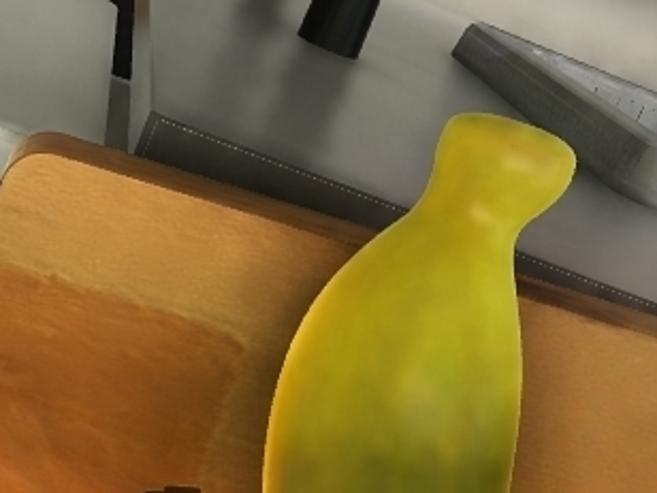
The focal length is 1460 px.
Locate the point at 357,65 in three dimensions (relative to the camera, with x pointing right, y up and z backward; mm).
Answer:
(7, 42, -339)

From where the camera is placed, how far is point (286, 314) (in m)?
0.190

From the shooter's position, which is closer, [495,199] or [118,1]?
[495,199]

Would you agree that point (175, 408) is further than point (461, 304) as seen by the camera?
Yes

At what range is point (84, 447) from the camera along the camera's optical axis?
0.629 ft

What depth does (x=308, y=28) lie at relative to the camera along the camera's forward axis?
0.344 meters

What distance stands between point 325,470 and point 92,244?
0.140 feet

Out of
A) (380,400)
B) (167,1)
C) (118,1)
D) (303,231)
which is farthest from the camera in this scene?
(118,1)

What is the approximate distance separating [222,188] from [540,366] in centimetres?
4.8

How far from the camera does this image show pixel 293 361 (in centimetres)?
17.3

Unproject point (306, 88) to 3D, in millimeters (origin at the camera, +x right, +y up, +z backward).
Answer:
(-4, 29, -271)

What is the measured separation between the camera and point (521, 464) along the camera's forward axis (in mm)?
200

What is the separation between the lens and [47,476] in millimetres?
192

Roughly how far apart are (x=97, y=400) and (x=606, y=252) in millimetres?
88

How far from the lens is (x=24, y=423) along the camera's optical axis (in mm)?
190

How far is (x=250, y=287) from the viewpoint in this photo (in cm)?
18.8

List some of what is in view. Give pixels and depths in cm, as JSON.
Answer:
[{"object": "yellow banana", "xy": [385, 344], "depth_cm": 16.4}]

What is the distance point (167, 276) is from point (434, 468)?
0.045 meters
